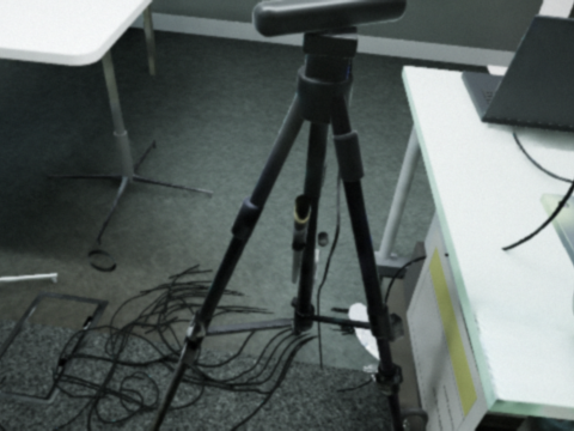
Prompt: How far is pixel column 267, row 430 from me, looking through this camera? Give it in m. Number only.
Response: 1.20

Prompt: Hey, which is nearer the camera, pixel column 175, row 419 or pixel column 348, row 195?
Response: pixel column 348, row 195

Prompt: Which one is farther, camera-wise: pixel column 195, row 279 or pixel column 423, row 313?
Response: pixel column 195, row 279

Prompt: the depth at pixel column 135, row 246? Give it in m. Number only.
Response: 1.67

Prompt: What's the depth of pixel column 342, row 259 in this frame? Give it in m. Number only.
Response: 1.68

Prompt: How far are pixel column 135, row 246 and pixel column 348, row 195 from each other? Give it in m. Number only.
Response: 1.27

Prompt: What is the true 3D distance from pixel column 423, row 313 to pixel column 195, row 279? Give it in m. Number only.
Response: 0.96

